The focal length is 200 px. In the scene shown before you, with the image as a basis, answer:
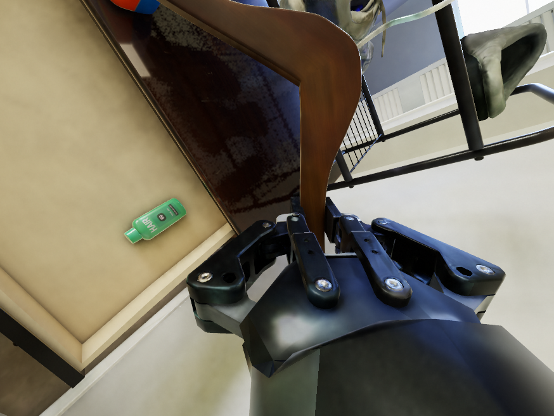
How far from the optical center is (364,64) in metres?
0.402

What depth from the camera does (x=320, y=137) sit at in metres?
0.140

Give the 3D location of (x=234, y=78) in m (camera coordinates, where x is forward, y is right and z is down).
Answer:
(0.405, -0.085, -0.262)

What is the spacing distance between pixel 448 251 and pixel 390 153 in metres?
1.351

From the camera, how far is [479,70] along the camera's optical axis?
0.238 m

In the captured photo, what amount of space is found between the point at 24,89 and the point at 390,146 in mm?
1418

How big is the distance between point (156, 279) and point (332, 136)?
0.386 metres

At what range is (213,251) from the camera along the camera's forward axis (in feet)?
1.240

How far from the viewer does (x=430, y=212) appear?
68.1 centimetres

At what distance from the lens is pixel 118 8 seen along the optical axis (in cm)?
27.9

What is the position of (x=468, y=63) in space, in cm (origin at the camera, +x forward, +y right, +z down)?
(25.9, 24.9, -19.0)

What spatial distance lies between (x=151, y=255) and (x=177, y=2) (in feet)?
1.190

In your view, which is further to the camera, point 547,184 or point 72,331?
point 547,184

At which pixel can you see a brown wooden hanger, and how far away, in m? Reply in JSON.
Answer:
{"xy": [314, 49], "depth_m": 0.131}

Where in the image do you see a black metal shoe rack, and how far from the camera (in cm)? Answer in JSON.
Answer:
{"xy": [447, 34], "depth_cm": 21.5}

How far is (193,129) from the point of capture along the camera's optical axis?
1.084ft

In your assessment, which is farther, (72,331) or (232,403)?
(232,403)

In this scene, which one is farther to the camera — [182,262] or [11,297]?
[182,262]

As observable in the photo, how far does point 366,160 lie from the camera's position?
1349 mm
